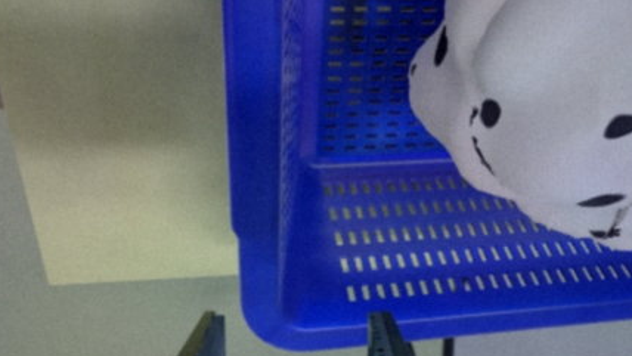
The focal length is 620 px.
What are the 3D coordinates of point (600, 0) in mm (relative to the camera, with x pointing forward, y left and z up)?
(190, -87, 54)

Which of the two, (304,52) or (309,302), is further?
(304,52)

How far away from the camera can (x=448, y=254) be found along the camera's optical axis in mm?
322

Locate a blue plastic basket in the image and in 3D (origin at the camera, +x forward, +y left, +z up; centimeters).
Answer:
(256, 25), at (20.5, 2.0, 5.0)

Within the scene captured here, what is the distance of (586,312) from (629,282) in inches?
1.19

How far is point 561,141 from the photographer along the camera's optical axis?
0.681 ft

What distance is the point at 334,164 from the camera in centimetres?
36.0

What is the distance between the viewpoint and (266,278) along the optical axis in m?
0.26

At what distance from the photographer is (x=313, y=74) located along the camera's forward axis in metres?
0.33

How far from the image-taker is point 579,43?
0.20m

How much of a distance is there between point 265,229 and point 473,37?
4.27 inches

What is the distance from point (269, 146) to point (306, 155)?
4.88 inches

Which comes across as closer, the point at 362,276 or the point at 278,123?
the point at 278,123

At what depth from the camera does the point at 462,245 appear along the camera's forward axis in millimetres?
328

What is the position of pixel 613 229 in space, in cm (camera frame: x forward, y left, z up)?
(25.1, -12.1, -2.1)

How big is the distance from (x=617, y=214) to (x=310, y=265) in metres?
0.14

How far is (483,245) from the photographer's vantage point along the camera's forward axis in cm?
32.9

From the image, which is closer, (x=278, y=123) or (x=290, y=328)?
(x=278, y=123)
